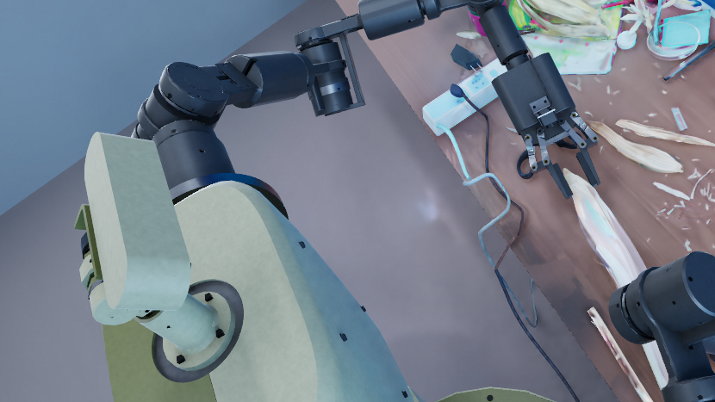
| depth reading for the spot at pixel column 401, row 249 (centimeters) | 218 |
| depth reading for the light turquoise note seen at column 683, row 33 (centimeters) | 122 |
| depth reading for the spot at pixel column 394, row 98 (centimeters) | 251 |
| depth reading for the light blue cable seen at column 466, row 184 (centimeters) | 116 |
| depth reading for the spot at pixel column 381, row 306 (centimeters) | 211 |
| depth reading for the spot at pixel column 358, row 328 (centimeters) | 70 |
